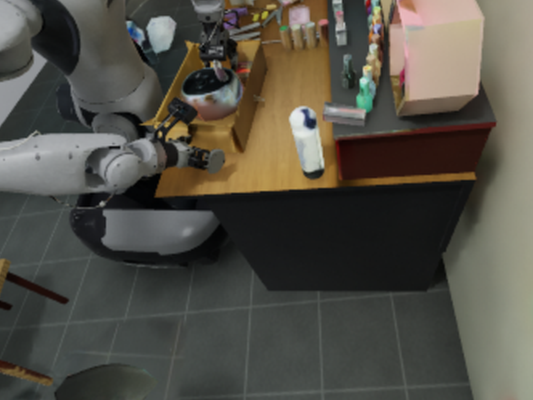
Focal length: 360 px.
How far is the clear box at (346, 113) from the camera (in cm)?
70.3
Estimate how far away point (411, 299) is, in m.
1.423
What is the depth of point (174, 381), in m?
1.431
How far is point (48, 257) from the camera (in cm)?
191.0
